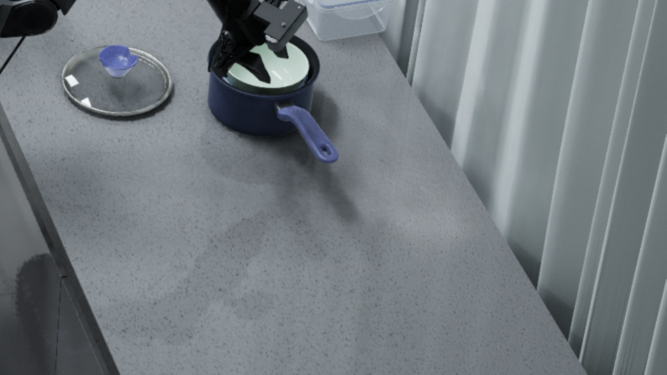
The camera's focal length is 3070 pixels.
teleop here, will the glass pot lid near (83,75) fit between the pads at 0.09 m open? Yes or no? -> No
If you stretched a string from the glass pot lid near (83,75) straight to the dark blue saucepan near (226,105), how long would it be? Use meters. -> ~0.23 m
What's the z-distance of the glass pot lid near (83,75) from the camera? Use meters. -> ~4.65 m
